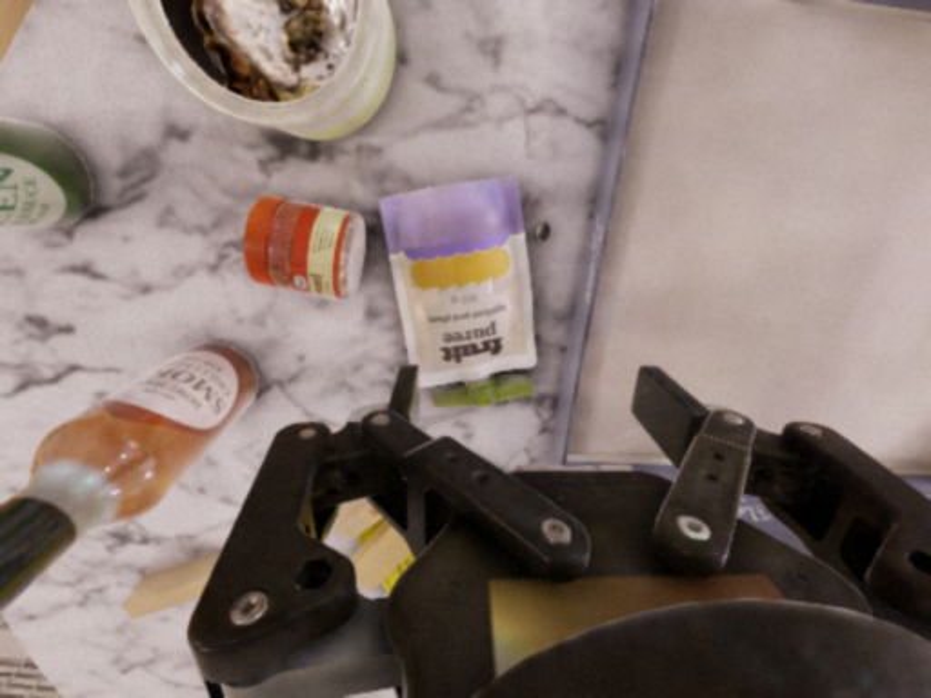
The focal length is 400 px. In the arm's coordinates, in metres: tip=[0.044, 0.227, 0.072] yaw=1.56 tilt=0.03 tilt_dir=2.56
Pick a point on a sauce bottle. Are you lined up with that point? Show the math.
Sauce bottle: pixel (213, 388)
Spot straight below the gripper: (501, 327)
Gap right in the image: about -0.152 m
Gap up in the image: about -0.027 m
Image right, in the arm's axes = (cos(yaw), sin(yaw)) = (cos(1.56), sin(1.56)) = (0.011, 1.000)
Image up, in the arm's axes = (-sin(yaw), cos(yaw)) = (-1.000, 0.011)
Move = gap right * image right + gap up * image up = -0.152 * (0.011, 1.000) + (-0.027) * (-1.000, 0.011) = (0.025, -0.152) m
Goal = tip + move = (0.044, 0.227) + (0.025, -0.152) = (0.069, 0.075) m
Distance to move = sqrt(0.025^2 + (-0.152)^2) = 0.154 m
Lined up (within 0.02 m)? 0.154 >= 0.02, so no
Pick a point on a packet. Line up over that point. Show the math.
Packet: pixel (451, 275)
Spot straight below the gripper: (501, 327)
Gap right in the image: about -0.029 m
Gap up in the image: about 0.031 m
Image right, in the arm's axes = (cos(yaw), sin(yaw)) = (cos(1.56), sin(1.56)) = (0.011, 1.000)
Image up, in the arm's axes = (-sin(yaw), cos(yaw)) = (-1.000, 0.011)
Move = gap right * image right + gap up * image up = -0.029 * (0.011, 1.000) + 0.031 * (-1.000, 0.011) = (-0.031, -0.029) m
Goal = tip + move = (0.044, 0.227) + (-0.031, -0.029) = (0.013, 0.198) m
Distance to move = sqrt((-0.031)^2 + (-0.029)^2) = 0.042 m
Lined up to begin with (within 0.02 m)? 0.042 >= 0.02, so no
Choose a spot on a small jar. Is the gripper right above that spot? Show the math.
Small jar: pixel (319, 233)
Spot straight below the gripper: (501, 327)
Gap right in the image: about -0.091 m
Gap up in the image: about 0.052 m
Image right, in the arm's axes = (cos(yaw), sin(yaw)) = (cos(1.56), sin(1.56)) = (0.011, 1.000)
Image up, in the arm's axes = (-sin(yaw), cos(yaw)) = (-1.000, 0.011)
Move = gap right * image right + gap up * image up = -0.091 * (0.011, 1.000) + 0.052 * (-1.000, 0.011) = (-0.053, -0.090) m
Goal = tip + move = (0.044, 0.227) + (-0.053, -0.090) = (-0.009, 0.137) m
Distance to move = sqrt((-0.053)^2 + (-0.090)^2) = 0.104 m
Lined up (within 0.02 m)? 0.104 >= 0.02, so no
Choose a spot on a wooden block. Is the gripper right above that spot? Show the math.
Wooden block: pixel (146, 602)
Spot straight below the gripper: (501, 327)
Gap right in the image: about -0.239 m
Gap up in the image: about -0.203 m
Image right, in the arm's axes = (cos(yaw), sin(yaw)) = (cos(1.56), sin(1.56)) = (0.011, 1.000)
Image up, in the arm's axes = (-sin(yaw), cos(yaw)) = (-1.000, 0.011)
Move = gap right * image right + gap up * image up = -0.239 * (0.011, 1.000) + (-0.203) * (-1.000, 0.011) = (0.200, -0.241) m
Goal = tip + move = (0.044, 0.227) + (0.200, -0.241) = (0.244, -0.014) m
Distance to move = sqrt(0.200^2 + (-0.241)^2) = 0.313 m
Lined up (within 0.02 m)? 0.313 >= 0.02, so no
